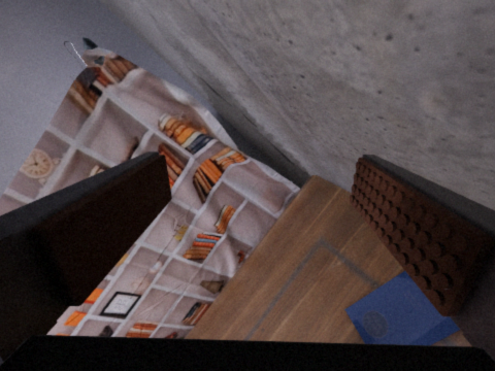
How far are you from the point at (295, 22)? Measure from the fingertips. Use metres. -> About 0.305m from the point at (295, 22).
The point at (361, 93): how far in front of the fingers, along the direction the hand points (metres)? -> 0.273m more.
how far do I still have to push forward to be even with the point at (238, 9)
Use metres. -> I'd say 0.358m.
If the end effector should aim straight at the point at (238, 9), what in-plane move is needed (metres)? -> Translate 0.040m left and 0.164m up.
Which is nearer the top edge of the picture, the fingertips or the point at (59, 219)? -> The fingertips are nearer the top of the picture than the point at (59, 219).
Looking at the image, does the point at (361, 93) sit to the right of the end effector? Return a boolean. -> true
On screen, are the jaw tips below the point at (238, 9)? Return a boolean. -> True.
